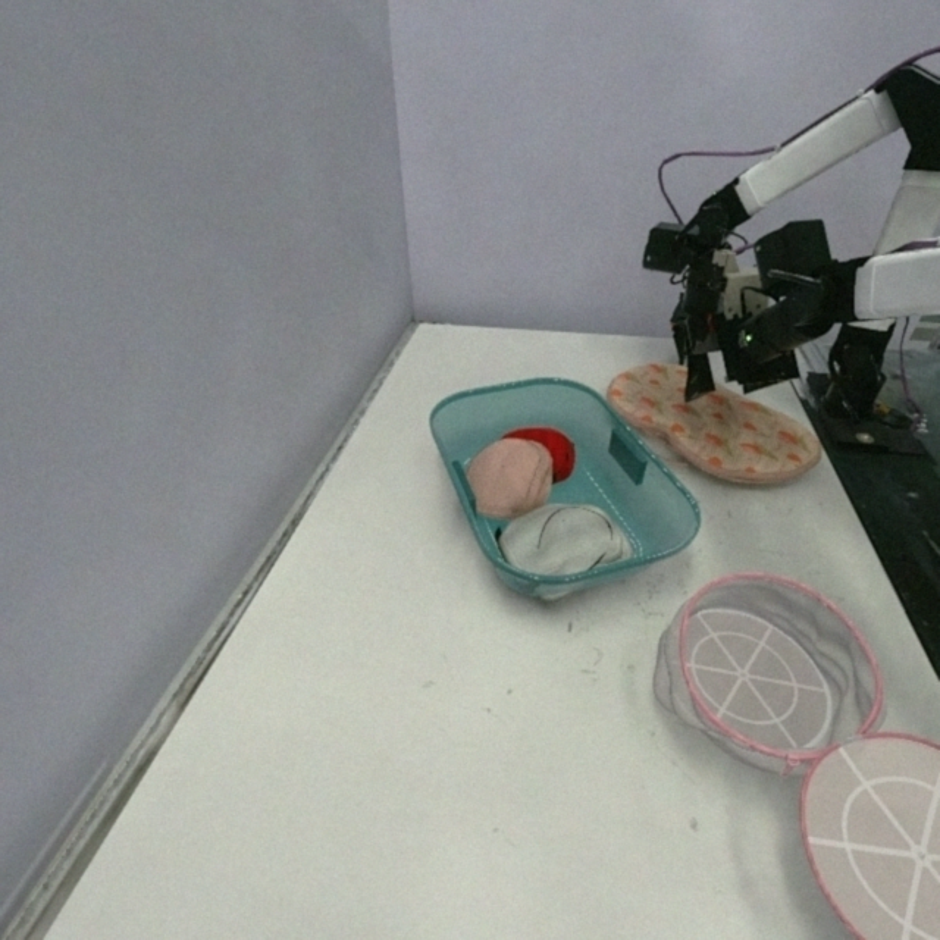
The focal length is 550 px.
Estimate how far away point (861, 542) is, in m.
0.663
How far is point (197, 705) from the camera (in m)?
0.521
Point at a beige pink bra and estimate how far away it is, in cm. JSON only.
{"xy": [508, 485], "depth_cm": 67.5}
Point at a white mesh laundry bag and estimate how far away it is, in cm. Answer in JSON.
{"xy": [867, 821], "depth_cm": 36.9}
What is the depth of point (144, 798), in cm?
46.0
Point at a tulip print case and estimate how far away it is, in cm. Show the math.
Location: (648, 400)
Opposite edges: (612, 379), (806, 471)
Apparent size = √((806 − 612)² + (471 − 379)²) = 215 px
True size ≈ 31.4 cm
Distance = focal length × true size ÷ apparent size = 550 × 31.4 ÷ 215 = 80.3 cm
